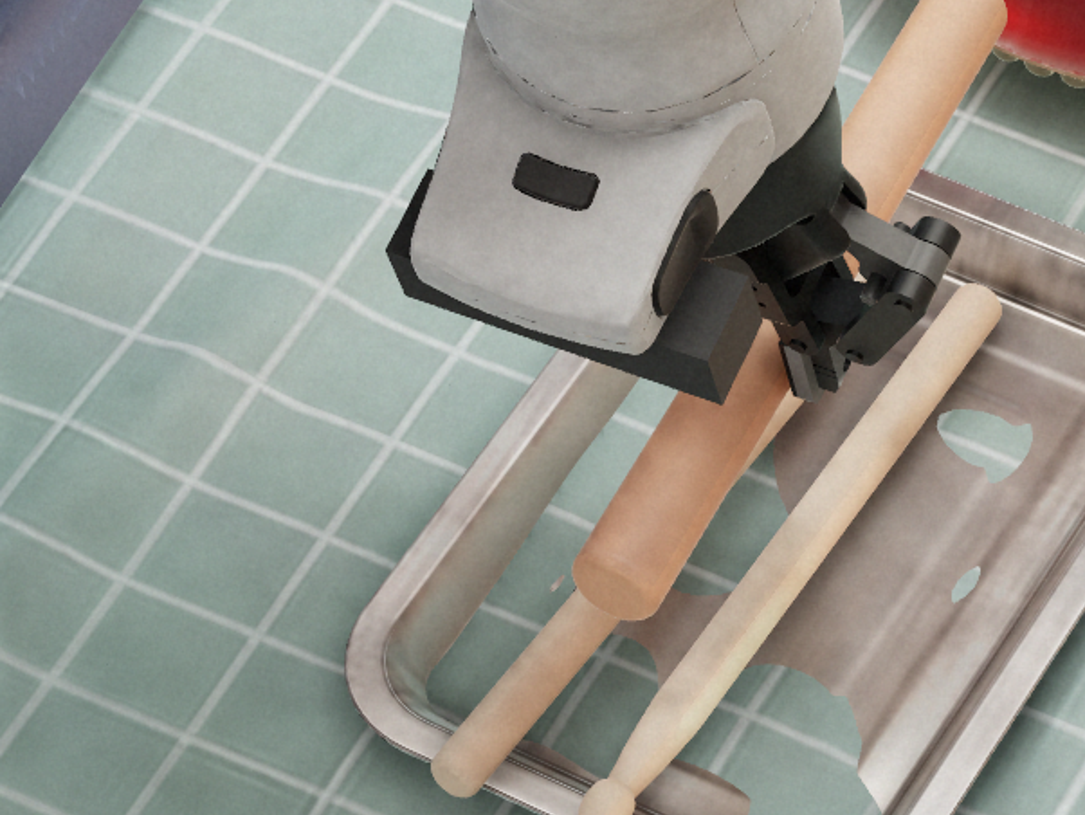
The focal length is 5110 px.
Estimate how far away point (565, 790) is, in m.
1.441
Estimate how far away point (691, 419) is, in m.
1.410
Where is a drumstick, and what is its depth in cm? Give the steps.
Location: (568, 657)
Edges: (501, 678), (542, 712)
Size in the image = sqrt((542 - 501)^2 + (712 - 678)^2) = 53 px
True size: about 1.5 cm
Depth = focal length * true size / size in the image = 5110 * 1.5 / 53 = 144.6 cm
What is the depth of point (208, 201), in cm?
160.3
